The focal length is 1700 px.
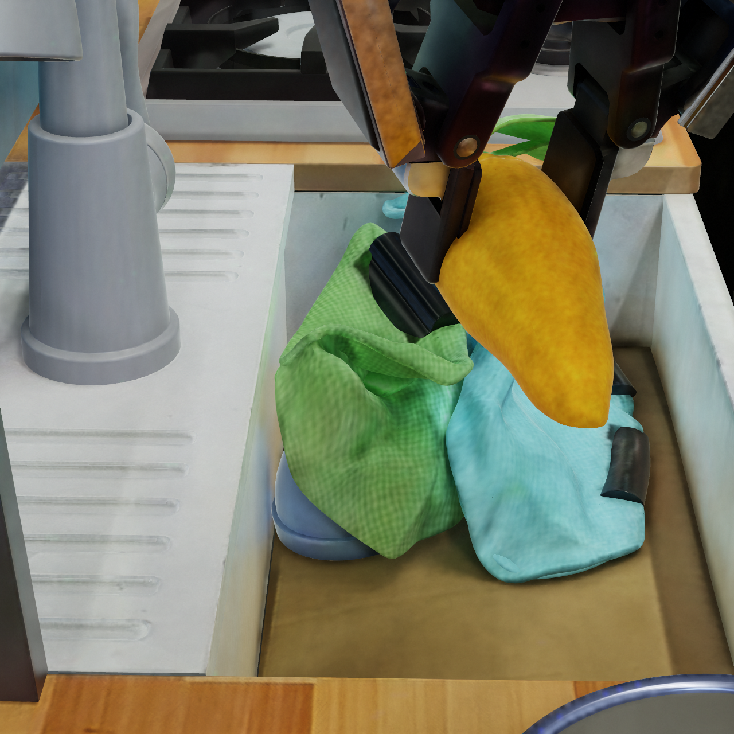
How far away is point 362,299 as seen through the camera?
597 mm

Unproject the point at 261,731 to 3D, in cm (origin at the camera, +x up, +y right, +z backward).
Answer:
(-8.1, -2.3, -37.8)

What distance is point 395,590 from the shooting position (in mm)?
578

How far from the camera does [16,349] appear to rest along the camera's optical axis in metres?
0.540

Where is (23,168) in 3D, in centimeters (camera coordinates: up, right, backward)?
(7.9, -13.7, -67.7)

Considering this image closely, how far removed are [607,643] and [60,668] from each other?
205mm

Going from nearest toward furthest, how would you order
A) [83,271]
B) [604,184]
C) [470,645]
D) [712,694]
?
[712,694], [604,184], [83,271], [470,645]

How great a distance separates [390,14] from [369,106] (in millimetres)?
24

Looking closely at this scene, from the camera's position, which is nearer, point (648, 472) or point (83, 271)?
point (83, 271)

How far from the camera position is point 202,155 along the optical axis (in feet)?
2.259

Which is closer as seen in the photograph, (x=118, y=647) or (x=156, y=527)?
(x=118, y=647)

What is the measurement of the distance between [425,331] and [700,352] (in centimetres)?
9.8

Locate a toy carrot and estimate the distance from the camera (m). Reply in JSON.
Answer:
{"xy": [546, 305], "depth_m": 0.392}

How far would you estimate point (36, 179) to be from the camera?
0.501 metres

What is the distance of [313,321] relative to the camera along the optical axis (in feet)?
1.929

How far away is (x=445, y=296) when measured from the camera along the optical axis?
42.6cm

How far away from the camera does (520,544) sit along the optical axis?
573 millimetres

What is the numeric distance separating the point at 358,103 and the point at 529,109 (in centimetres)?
32.6
